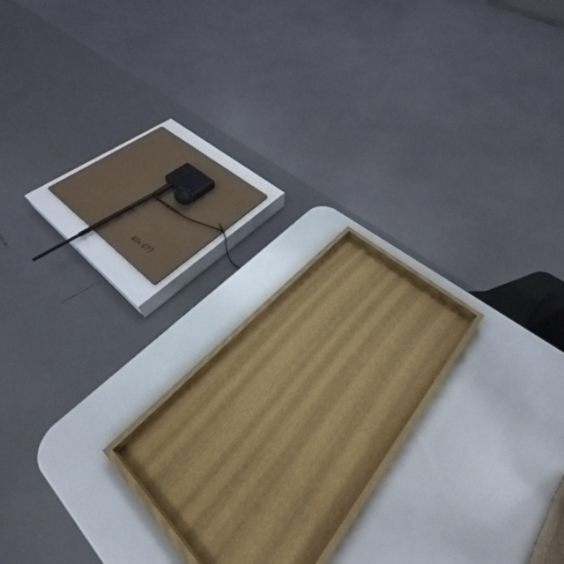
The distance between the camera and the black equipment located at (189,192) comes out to 1513 millimetres.
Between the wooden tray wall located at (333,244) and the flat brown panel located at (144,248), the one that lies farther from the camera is the flat brown panel.
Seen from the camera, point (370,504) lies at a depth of 399 millimetres.
